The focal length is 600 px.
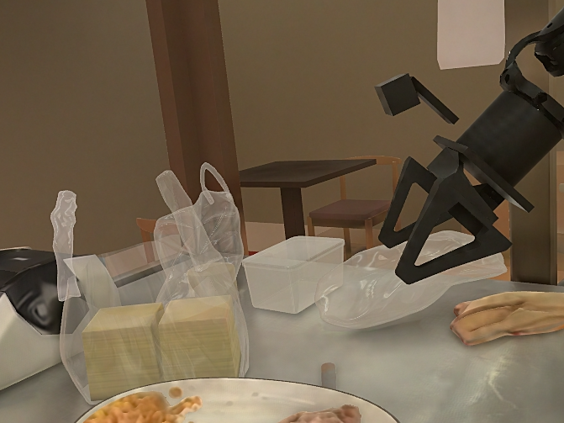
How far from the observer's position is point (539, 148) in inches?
17.64

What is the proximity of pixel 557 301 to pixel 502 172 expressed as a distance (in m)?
0.410

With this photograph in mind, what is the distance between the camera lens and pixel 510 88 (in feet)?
1.514

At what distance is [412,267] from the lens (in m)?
0.444

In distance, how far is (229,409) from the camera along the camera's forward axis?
60.6 centimetres

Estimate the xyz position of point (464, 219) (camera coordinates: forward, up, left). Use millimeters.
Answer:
(427, -6, -129)

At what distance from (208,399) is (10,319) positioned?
29.2 cm

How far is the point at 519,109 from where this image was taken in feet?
1.458

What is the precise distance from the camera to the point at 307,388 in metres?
0.599

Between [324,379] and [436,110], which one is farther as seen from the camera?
[324,379]

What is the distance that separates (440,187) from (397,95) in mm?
79

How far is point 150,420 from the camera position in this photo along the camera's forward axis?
23.24 inches

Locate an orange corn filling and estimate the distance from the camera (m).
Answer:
(151, 408), 0.604 m

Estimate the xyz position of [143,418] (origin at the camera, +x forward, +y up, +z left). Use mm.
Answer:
(589, -207, 139)

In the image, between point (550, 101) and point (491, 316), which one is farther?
point (491, 316)

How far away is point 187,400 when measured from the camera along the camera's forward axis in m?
0.621

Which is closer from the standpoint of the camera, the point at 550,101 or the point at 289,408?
the point at 550,101

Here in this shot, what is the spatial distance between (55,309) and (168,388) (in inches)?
9.50
